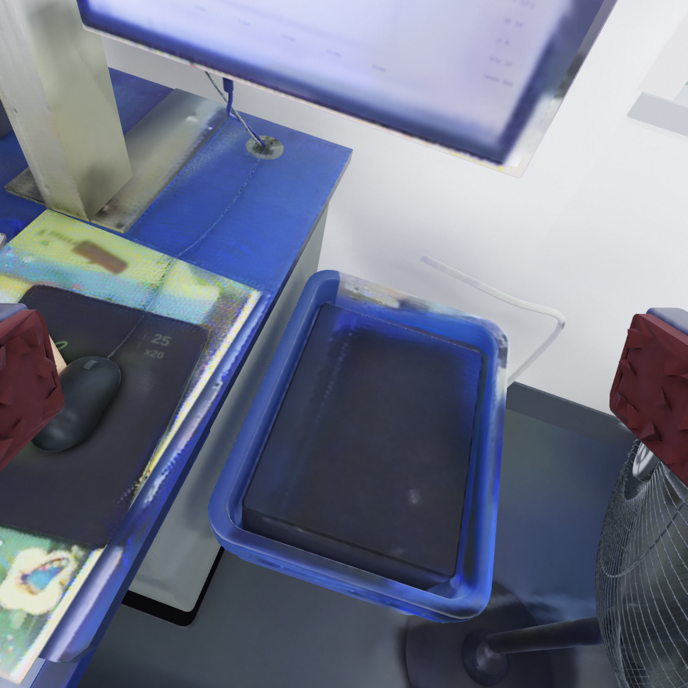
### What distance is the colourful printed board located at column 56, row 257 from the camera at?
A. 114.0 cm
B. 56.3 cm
B

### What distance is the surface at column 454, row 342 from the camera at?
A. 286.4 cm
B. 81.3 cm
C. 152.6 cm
B

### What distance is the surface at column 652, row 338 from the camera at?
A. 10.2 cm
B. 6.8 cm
B

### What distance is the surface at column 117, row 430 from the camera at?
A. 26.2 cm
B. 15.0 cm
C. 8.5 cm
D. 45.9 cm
D

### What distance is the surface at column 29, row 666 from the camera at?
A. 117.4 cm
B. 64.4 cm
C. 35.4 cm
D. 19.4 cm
C

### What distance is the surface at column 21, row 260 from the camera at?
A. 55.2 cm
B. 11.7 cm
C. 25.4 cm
A

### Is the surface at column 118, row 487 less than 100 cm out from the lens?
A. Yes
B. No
A

